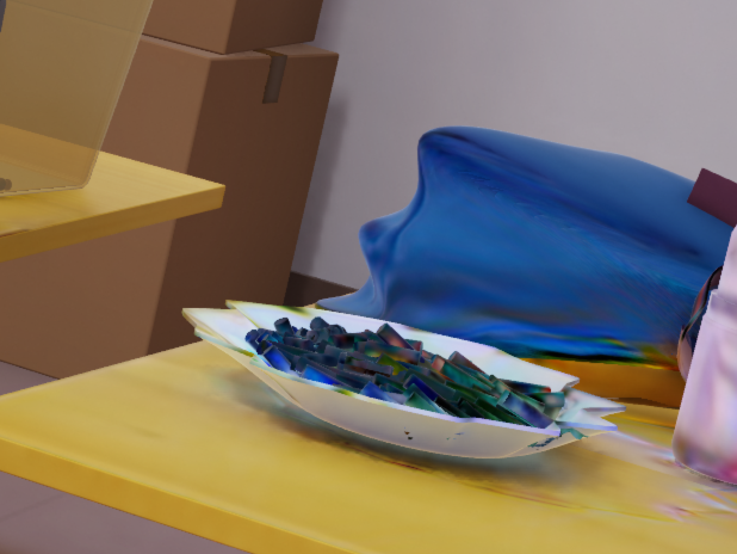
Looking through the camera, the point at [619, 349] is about 1.5 meters away.
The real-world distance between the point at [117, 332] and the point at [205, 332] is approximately 2.1 meters.
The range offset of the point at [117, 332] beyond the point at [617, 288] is 1.9 meters.
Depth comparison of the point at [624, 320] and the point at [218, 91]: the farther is the point at [218, 91].
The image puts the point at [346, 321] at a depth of 1.5 meters.
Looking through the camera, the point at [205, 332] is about 1.4 meters away.
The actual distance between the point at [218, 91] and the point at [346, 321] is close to 1.9 meters.
